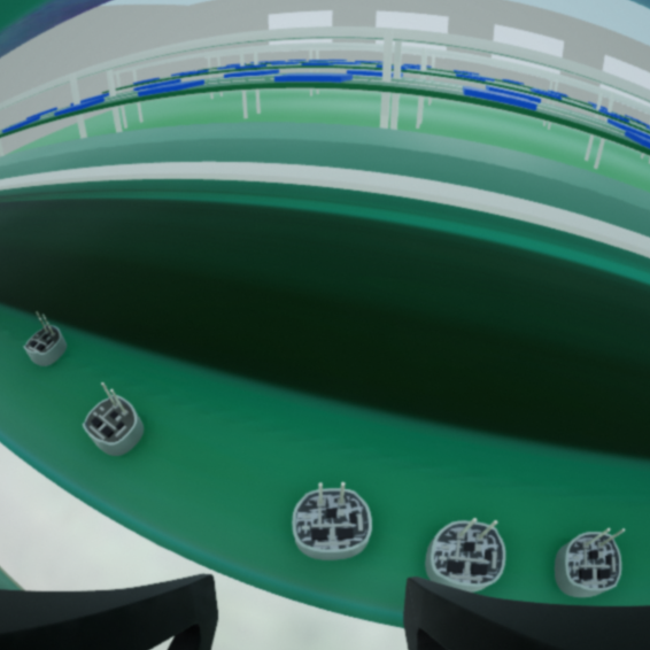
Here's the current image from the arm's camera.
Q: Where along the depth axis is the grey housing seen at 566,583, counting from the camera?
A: about 9.9 cm
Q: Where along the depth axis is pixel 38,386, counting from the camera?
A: about 18.1 cm
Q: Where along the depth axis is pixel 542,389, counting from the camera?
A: about 18.3 cm
